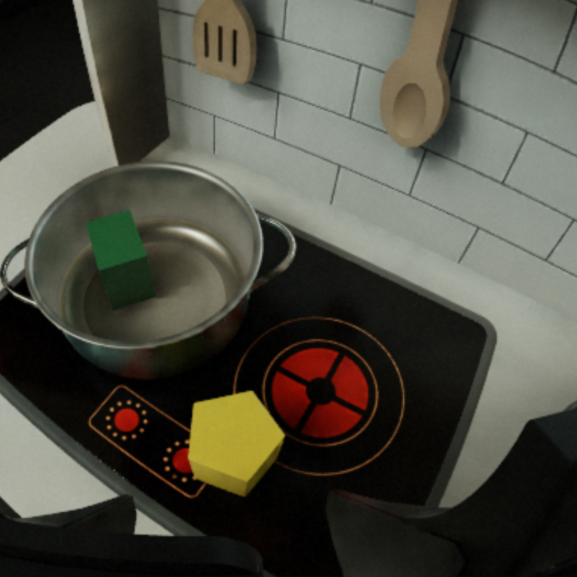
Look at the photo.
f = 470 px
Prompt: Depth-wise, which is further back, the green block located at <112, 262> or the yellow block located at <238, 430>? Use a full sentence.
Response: Of the green block located at <112, 262> and the yellow block located at <238, 430>, the one farther from the camera is the green block.

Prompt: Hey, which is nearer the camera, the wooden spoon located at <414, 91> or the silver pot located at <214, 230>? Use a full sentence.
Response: Depth-wise, of the wooden spoon located at <414, 91> and the silver pot located at <214, 230>, the nearer is the wooden spoon.

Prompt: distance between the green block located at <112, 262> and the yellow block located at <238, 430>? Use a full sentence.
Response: Measured in 3D, the distance from the green block located at <112, 262> to the yellow block located at <238, 430> is 0.107m.

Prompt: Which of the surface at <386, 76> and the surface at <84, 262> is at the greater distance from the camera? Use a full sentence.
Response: For the surface at <386, 76> versus the surface at <84, 262>, the deeper object is the surface at <84, 262>.

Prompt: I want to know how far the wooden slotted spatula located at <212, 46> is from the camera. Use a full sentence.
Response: From where the picture was taken, the wooden slotted spatula located at <212, 46> is about 0.243m away.

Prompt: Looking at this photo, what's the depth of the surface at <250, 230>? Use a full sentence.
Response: The camera's distance to the surface at <250, 230> comes out to 0.236m.

